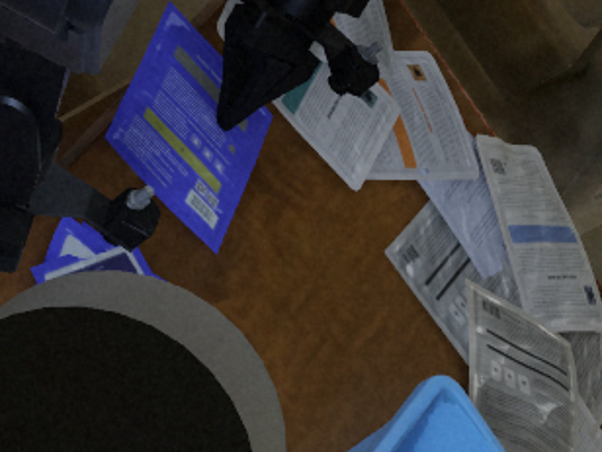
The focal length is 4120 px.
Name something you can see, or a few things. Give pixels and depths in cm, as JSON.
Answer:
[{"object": "pale blue white packet", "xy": [487, 239], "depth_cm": 324.3}, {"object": "silver grey packet", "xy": [444, 274], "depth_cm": 318.8}]

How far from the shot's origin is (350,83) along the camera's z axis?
115.87 inches

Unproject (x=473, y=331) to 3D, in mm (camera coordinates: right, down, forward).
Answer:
(133, 81, 3174)

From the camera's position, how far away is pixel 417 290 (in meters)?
3.153

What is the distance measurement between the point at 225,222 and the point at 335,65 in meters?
0.146

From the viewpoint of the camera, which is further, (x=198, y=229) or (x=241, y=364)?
(x=198, y=229)

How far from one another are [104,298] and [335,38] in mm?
1341

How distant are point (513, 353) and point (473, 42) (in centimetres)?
102.1

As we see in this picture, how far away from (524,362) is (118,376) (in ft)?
5.142

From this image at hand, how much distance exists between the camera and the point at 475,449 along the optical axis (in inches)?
115.09

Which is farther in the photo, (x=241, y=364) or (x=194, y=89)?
(x=194, y=89)

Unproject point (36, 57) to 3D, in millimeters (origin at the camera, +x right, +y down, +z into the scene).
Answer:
(-154, -97, 2396)

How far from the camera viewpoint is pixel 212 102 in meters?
3.045

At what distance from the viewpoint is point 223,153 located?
3031mm

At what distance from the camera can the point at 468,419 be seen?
2.915m

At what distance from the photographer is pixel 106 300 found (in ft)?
5.478

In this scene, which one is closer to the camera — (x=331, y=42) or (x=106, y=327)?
(x=106, y=327)

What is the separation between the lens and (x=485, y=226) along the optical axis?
3248 mm
